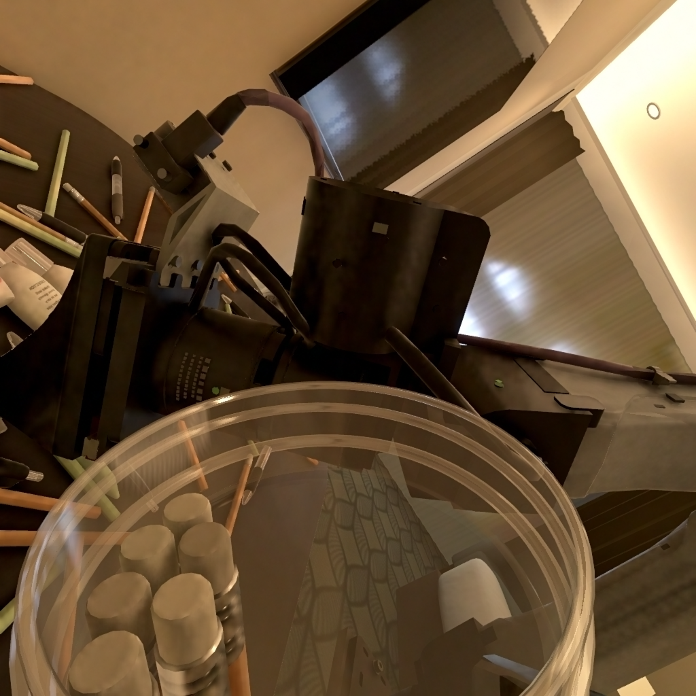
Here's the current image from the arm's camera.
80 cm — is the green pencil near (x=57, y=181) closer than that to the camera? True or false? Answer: True
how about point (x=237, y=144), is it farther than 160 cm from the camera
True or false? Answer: False
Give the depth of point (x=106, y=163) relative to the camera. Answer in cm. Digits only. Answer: 53.3
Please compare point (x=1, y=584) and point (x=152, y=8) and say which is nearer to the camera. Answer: point (x=1, y=584)
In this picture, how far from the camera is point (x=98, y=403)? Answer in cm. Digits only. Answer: 19.5
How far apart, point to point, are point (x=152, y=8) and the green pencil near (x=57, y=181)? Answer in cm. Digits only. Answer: 24.6
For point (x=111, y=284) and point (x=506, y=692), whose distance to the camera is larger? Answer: point (x=111, y=284)
